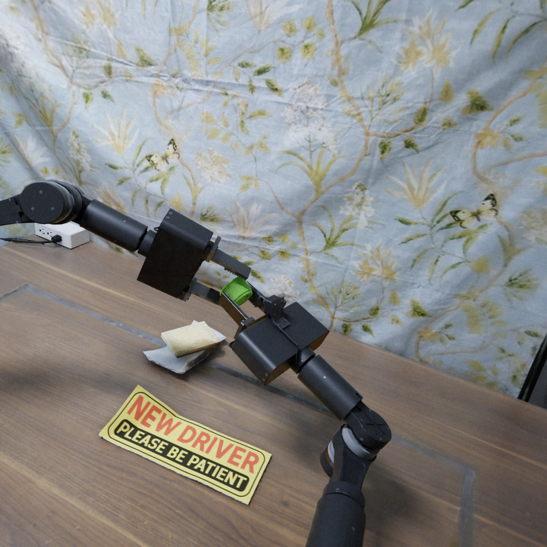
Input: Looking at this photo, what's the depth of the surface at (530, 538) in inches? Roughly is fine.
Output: From where the picture was taken, the surface at (530, 538) is about 27in away.
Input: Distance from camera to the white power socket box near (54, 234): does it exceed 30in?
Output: Yes.
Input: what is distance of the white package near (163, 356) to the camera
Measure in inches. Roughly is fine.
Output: In camera coordinates, the white package near (163, 356) has a depth of 35in.
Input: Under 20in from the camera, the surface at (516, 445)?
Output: No.
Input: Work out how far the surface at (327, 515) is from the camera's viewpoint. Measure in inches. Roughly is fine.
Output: The z-distance from the camera to the surface at (327, 515) is 19in.
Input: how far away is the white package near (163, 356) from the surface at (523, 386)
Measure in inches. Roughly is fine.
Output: The distance of the surface at (523, 386) from the white package near (163, 356) is about 31in.
